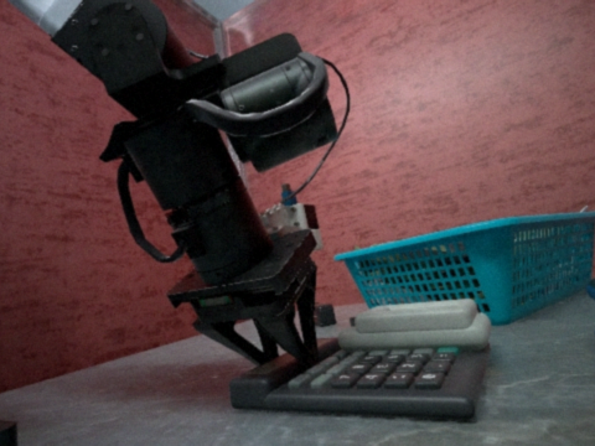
please estimate depth for the dark grey calculator at (x=393, y=383)
(in meters)
Answer: 0.201
Give the depth of the point at (x=495, y=175) relative to the camera. (in meters)
Answer: 0.744
Let me check the distance from the point at (x=221, y=93) to the teal plastic basket at (x=493, y=276). (in meters)
Answer: 0.310
Is the point at (x=4, y=394) farther from the camera than the teal plastic basket at (x=493, y=276), or is it the other way around?
Answer: point at (x=4, y=394)
Say whether the point at (x=221, y=93) is located less than 0.4 metres from the camera that shot this.
Answer: yes
